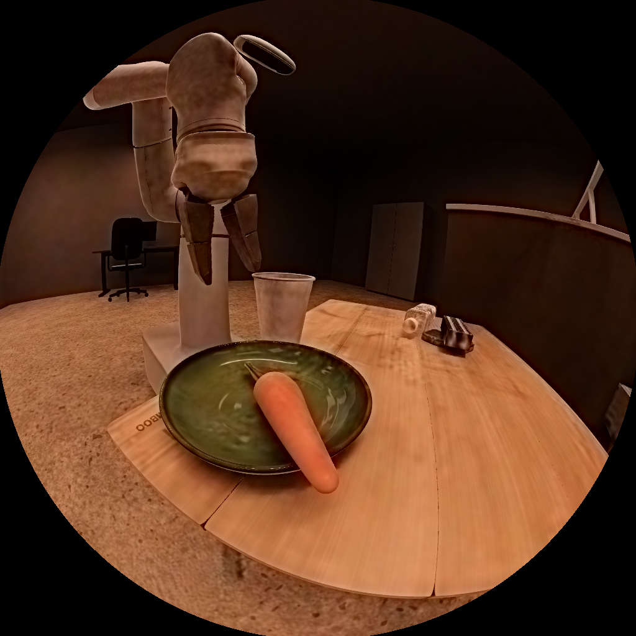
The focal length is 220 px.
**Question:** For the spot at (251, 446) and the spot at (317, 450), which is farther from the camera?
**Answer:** The spot at (251, 446) is farther.

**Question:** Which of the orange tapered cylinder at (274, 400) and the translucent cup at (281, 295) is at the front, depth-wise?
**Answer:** Going with the orange tapered cylinder.

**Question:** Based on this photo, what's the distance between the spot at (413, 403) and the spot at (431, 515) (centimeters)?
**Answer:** It comes to 15.1 centimetres.

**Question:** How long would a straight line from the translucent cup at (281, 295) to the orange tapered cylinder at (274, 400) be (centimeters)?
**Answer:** Roughly 19.0 centimetres in a straight line.

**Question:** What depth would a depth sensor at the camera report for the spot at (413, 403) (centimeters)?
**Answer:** 24.0 centimetres or so.

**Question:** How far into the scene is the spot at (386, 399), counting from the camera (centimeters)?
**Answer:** Estimated at 24.8 centimetres.

